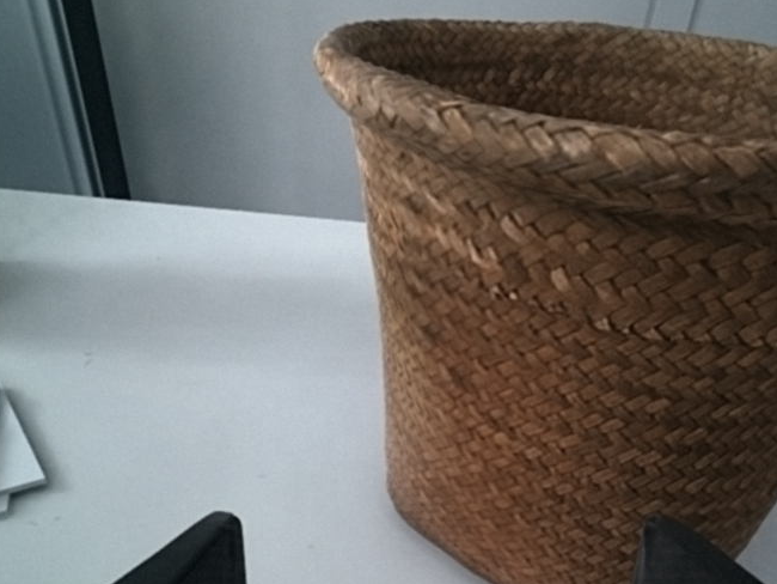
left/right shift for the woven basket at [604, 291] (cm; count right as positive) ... 4.7
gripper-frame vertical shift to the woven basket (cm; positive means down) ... -2.6
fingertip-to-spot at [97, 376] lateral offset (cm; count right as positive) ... -23.3
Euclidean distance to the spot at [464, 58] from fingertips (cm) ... 29.3
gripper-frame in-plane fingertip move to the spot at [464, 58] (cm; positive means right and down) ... [1.4, -10.5]
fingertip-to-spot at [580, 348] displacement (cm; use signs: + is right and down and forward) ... [4.4, -0.5, 9.6]
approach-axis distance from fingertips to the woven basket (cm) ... 8.6
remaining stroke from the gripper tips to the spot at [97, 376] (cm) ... 32.2
